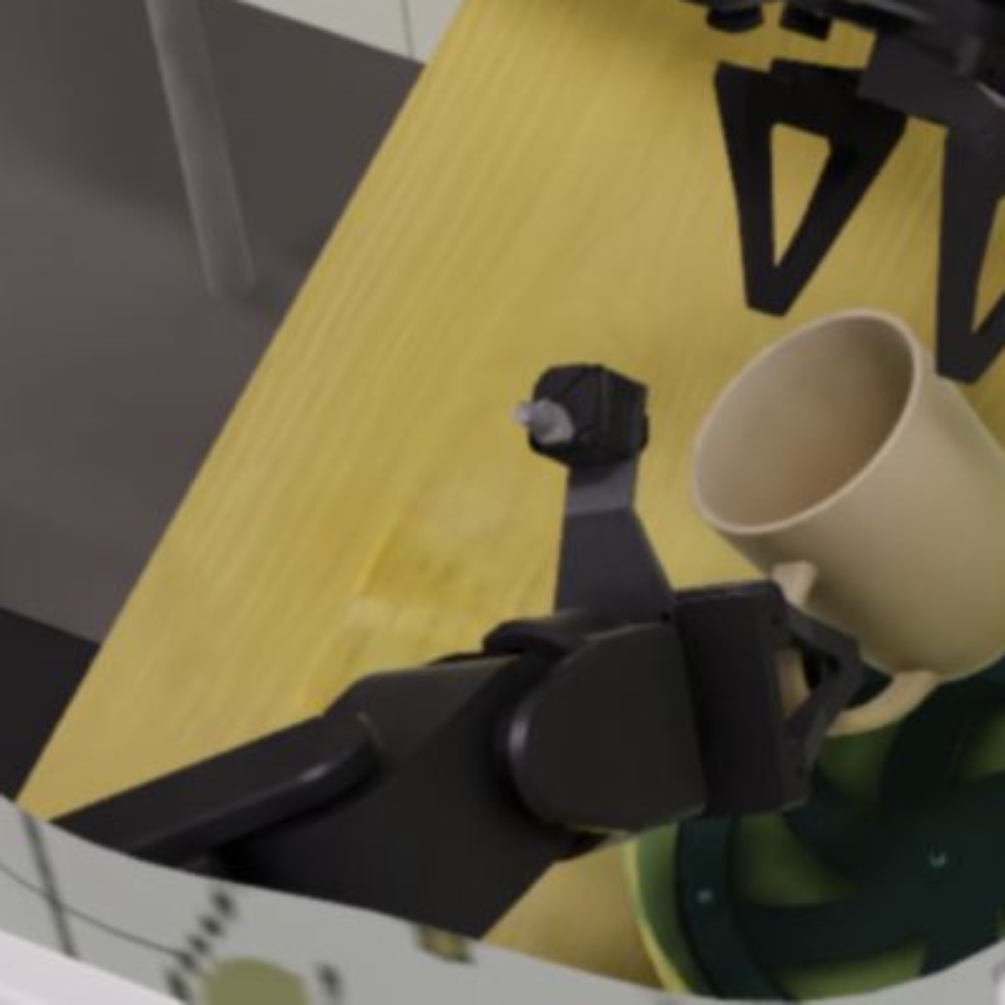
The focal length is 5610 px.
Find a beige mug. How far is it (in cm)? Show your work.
Pixel: (811, 474)
Edges: (772, 342), (965, 675)
Apparent span = sqrt((965 - 772)^2 + (675 - 342)^2) = 385 px
Physical span: about 12.2 cm
Depth = focal length * physical span / apparent span = 5610 * 12.2 / 385 = 177.8 cm
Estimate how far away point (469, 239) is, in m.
2.006
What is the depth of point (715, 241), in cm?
200.2
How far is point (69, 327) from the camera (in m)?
2.881
